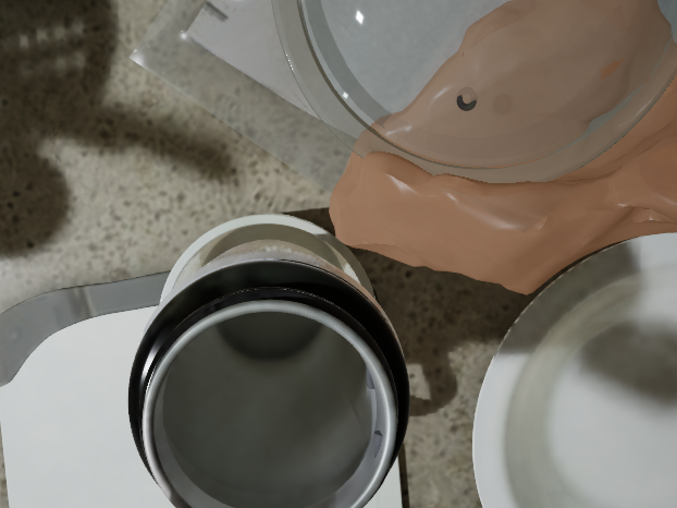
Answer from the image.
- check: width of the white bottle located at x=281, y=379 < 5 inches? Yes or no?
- yes
